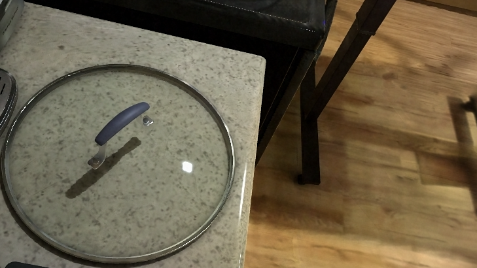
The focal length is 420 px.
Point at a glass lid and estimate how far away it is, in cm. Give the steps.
Position in the image: (141, 180)
Edge pixels: (1, 163), (235, 163)
Size in pixels = 235 - 1 = 234 px
Real size ~ 30.7 cm
Depth = focal length * real size / size in pixels = 420 * 30.7 / 234 = 55.1 cm
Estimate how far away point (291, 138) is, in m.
1.727
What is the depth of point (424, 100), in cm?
195.2
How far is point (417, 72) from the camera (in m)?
2.036
